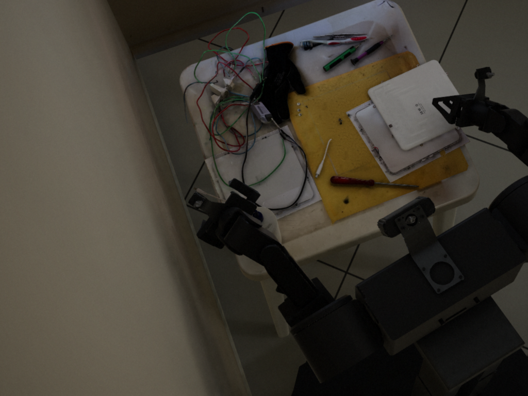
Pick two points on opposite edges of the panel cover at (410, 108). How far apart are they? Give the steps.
Actual size ~ 19.5 cm
Edges: (384, 121), (455, 88)
Size in the image = sqrt((455 - 384)**2 + (121 - 88)**2) = 78 px
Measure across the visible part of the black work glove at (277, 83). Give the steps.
Actual size ~ 9.9 cm
Edges: (263, 87), (301, 77)
Size in the image = sqrt((301 - 263)**2 + (87 - 77)**2) = 39 px
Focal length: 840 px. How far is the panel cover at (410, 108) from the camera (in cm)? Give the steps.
Distance = focal length * actual size / size in the image = 840 * 19.5 / 78 = 210.0 cm
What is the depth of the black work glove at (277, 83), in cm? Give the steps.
Distance = focal length * actual size / size in the image = 840 * 9.9 / 39 = 213.2 cm
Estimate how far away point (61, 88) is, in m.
1.131
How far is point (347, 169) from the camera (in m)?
2.027
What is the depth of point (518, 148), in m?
1.830
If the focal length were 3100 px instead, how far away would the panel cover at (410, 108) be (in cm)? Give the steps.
Distance = focal length * actual size / size in the image = 3100 * 19.5 / 78 = 775.0 cm
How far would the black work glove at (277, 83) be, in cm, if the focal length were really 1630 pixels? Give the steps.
Distance = focal length * actual size / size in the image = 1630 * 9.9 / 39 = 413.8 cm
